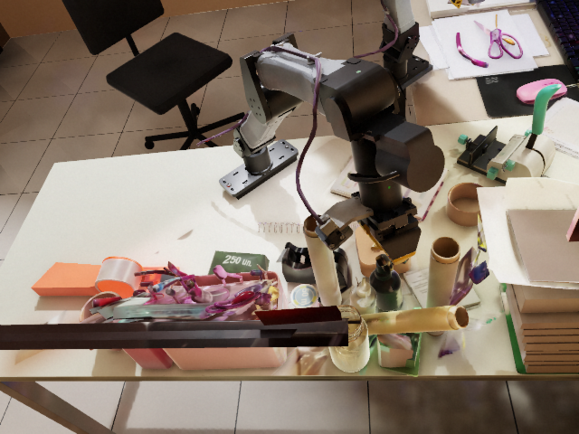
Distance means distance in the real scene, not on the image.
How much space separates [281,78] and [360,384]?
1159 mm

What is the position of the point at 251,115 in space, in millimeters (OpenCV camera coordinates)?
(-72, -194, 913)

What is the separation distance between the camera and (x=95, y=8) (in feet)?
6.384

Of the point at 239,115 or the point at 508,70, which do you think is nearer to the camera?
the point at 508,70

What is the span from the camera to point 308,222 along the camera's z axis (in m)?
0.742

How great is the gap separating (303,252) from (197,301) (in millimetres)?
242

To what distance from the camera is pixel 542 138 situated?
0.992m

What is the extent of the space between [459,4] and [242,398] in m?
1.342

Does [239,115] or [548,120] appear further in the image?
[239,115]

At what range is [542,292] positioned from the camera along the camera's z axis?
66.6 centimetres

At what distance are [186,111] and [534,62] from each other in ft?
4.900

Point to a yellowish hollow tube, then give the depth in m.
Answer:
(416, 324), 0.701 m

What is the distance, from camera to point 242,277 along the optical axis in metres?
0.868

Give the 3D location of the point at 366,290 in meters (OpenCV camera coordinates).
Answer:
(0.129, 0.123, 0.798)

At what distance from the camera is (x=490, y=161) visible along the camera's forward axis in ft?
3.315

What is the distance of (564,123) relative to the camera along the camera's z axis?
3.626ft

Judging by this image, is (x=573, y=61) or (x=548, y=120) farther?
(x=573, y=61)

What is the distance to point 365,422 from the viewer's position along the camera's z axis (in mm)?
1472
